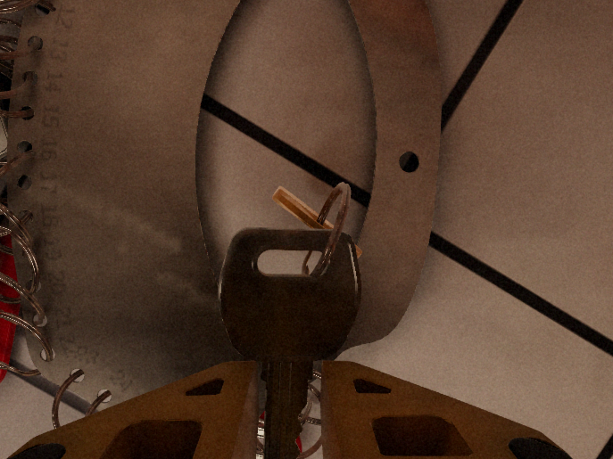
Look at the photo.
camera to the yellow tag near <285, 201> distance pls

0.103 meters or so.

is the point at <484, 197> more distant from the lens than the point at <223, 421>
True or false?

true

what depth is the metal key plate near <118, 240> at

Roughly 0.146 meters.

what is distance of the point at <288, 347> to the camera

0.092 meters.

